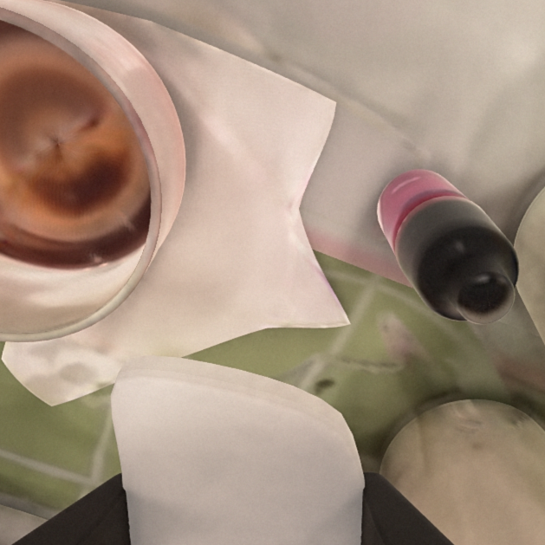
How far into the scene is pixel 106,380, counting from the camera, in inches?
7.1 inches
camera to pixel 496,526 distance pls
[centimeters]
12.7 centimeters
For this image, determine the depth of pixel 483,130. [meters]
0.156 meters
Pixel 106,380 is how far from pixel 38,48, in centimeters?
8.9 centimeters
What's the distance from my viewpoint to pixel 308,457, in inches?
2.7 inches
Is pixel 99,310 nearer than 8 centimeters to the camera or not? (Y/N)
N
